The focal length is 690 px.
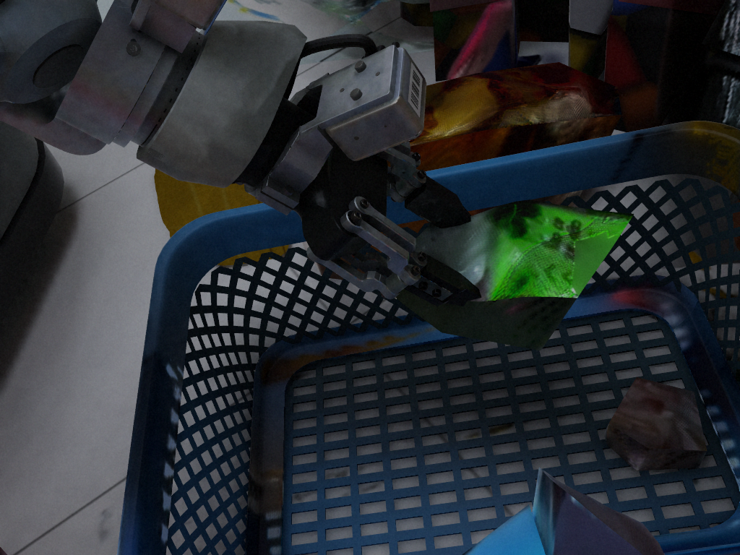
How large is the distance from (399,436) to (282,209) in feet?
0.925

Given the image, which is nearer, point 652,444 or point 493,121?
point 652,444

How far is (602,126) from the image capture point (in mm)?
632

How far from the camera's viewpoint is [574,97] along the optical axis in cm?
62.1

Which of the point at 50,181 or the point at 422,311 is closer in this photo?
the point at 422,311

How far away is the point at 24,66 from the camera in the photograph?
0.936ft

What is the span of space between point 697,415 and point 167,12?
0.443m

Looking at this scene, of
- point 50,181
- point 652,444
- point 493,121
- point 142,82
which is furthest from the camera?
point 50,181

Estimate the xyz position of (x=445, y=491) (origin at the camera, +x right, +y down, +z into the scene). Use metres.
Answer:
(0.058, 0.165, 0.535)

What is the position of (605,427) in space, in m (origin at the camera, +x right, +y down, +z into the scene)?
(0.183, 0.116, 0.540)

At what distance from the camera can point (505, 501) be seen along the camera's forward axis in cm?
51.9

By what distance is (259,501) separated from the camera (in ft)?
1.805

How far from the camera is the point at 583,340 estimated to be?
0.592 meters

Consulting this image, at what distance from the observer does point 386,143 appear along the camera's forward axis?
1.075 ft

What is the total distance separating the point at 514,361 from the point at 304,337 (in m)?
0.189

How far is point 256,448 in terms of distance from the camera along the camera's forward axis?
0.575 m

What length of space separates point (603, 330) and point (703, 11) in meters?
0.295
